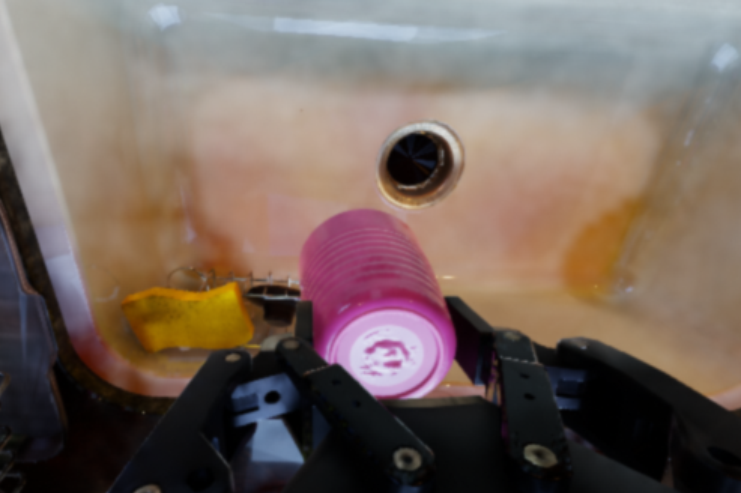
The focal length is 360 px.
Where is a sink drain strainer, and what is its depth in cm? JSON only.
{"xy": [408, 163], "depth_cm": 52.5}
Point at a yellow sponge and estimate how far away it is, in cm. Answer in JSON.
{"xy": [194, 311], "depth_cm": 36.4}
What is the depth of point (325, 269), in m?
0.162
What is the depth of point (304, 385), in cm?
9.7
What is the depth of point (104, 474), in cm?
40.0
